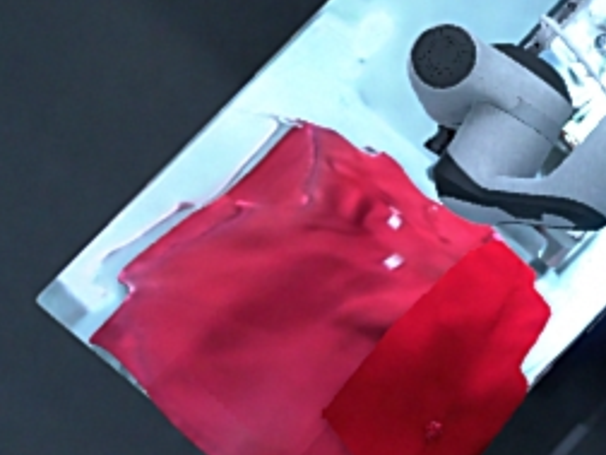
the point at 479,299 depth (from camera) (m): 2.42
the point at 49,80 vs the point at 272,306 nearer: point at 272,306
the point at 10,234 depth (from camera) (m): 3.30
